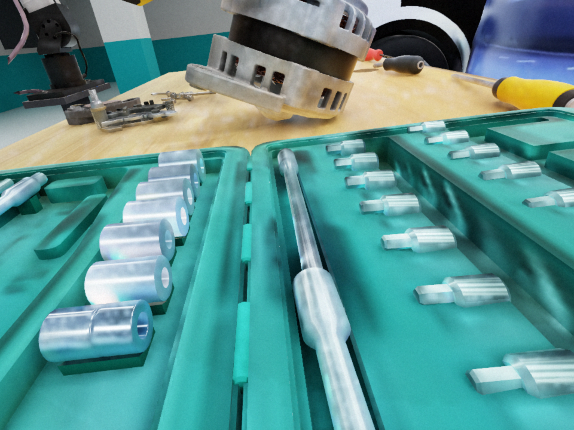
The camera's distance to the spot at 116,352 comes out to 7.5 centimetres.
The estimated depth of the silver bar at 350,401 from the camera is 5.6 centimetres.
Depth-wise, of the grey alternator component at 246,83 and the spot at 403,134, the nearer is the spot at 403,134.
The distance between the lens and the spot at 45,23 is 60.5 centimetres.
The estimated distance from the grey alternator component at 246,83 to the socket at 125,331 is 24.6 centimetres.
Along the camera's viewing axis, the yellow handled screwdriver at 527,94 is 27.1 centimetres out.
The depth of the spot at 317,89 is 28.2 centimetres.
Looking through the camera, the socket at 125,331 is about 7.4 centimetres away.
